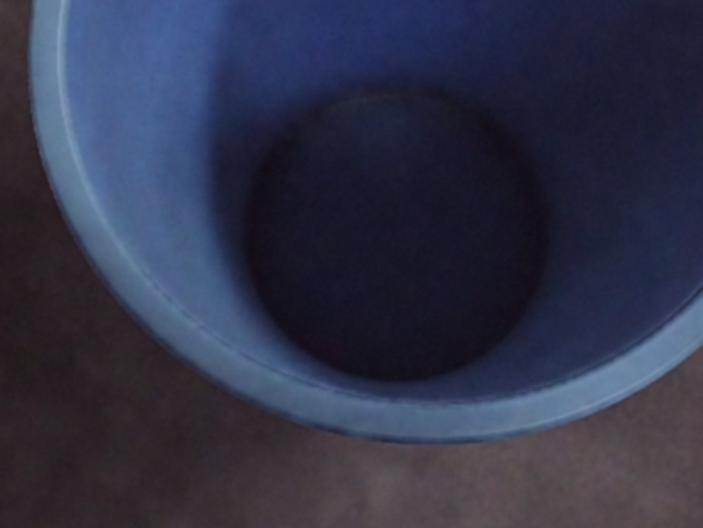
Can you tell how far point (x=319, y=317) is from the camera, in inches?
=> 9.7 in
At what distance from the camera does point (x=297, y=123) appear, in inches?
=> 9.9 in
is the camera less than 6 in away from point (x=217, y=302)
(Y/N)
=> N
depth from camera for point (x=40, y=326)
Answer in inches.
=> 9.8 in
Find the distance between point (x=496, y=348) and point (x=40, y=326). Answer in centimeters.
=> 8.1 cm
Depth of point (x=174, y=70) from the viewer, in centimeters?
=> 19.3 cm
